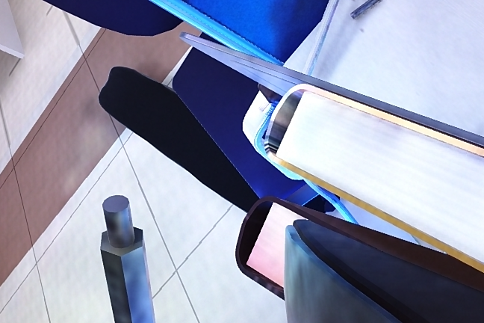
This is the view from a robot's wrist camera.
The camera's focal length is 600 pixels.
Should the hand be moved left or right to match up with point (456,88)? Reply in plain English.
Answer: Right!
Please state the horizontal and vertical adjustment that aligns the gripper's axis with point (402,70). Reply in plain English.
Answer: You'd move 15.9 centimeters right and 3.1 centimeters down.
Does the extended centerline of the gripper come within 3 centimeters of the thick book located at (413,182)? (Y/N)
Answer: N
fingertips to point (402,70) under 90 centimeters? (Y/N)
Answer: Y
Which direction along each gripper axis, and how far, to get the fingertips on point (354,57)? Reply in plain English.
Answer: It's 13.3 centimeters right, 2.7 centimeters down and 38.9 centimeters forward.
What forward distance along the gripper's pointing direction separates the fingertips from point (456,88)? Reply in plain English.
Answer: Looks like 31.4 centimeters.
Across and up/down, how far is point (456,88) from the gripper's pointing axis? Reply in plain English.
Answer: Shift 18.3 centimeters right and 3.6 centimeters down.
